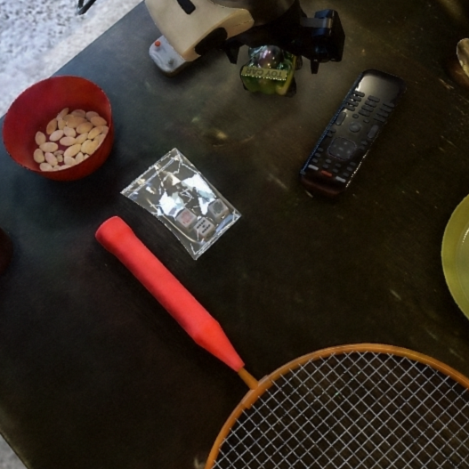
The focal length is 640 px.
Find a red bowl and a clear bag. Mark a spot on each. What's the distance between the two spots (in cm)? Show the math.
Red bowl: pixel (87, 97), depth ≈ 71.1 cm
Clear bag: pixel (182, 187), depth ≈ 67.6 cm
Gap across the image ≈ 15.1 cm
Depth gap = 71.1 - 67.6 = 3.5 cm
Distance = √(gap across the image² + depth gap²) = √(15.1² + 3.5²) = 15.5 cm
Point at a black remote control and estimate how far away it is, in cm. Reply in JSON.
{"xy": [379, 95], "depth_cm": 68.2}
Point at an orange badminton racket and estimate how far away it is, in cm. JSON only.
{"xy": [192, 322], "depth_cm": 60.5}
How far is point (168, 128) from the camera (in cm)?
71.3
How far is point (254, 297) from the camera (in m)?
0.634
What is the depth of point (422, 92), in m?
0.701
